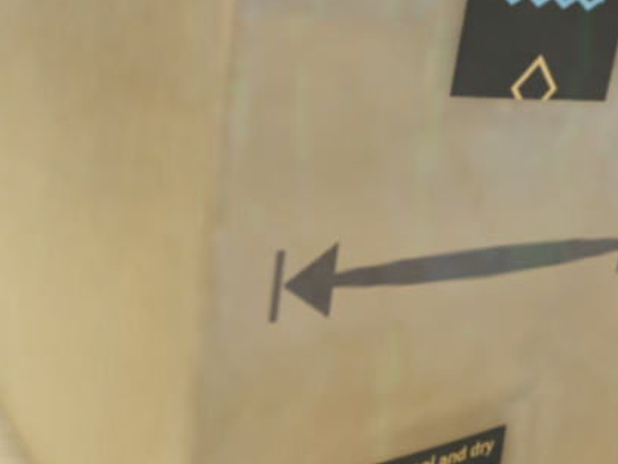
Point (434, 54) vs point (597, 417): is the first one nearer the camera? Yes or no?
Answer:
Yes
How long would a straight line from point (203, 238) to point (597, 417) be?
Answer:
My estimate is 19.8 centimeters.
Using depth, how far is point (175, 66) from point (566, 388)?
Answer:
Roughly 19.4 centimeters.
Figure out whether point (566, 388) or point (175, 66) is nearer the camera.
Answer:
Looks like point (175, 66).
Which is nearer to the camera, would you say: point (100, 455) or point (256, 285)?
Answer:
Point (256, 285) is in front.
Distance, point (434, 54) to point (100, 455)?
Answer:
About 17.9 centimeters.
